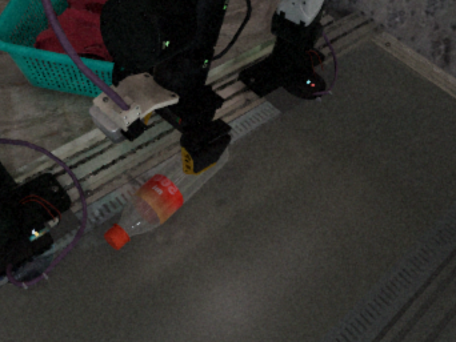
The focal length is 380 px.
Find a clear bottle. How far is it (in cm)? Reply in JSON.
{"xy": [151, 213], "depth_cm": 52.3}
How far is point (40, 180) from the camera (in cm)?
58.6
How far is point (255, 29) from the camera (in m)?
0.850
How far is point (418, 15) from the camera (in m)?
0.828
